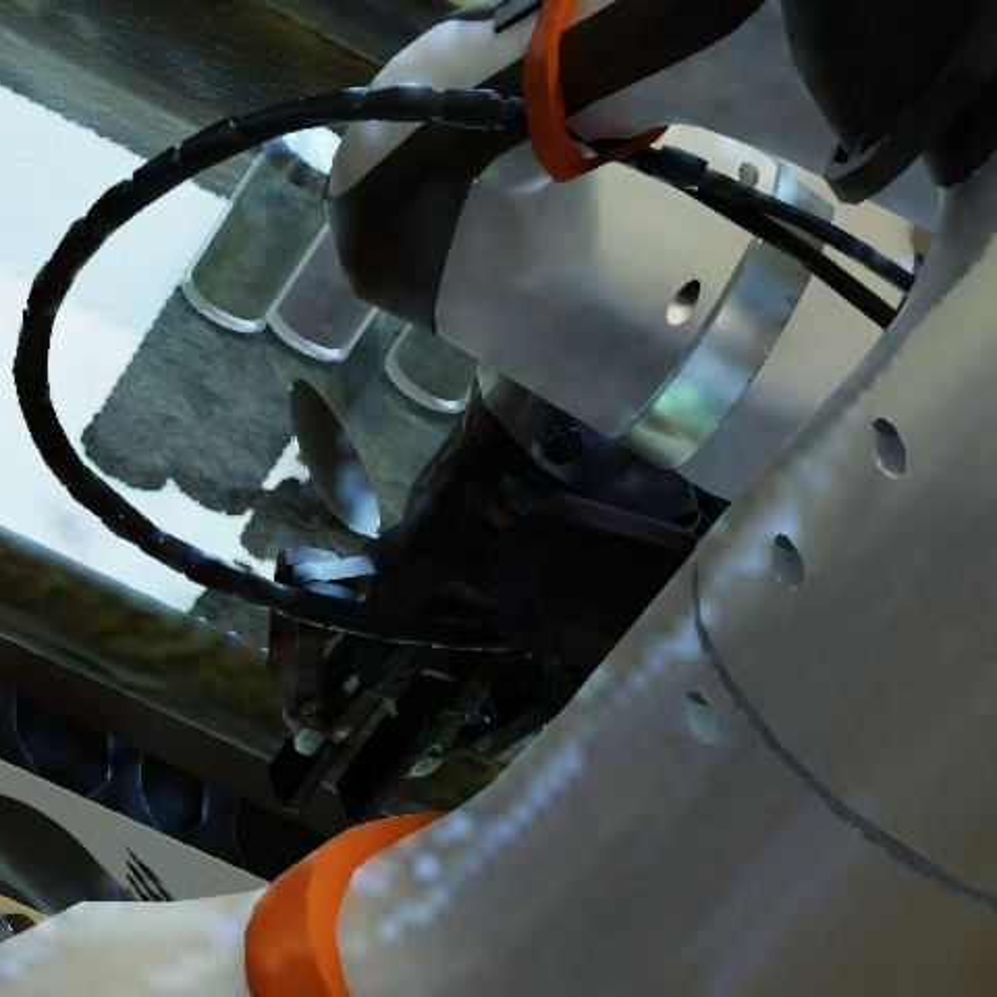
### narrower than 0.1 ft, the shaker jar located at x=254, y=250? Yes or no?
no

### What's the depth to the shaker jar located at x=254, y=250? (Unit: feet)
5.4 ft

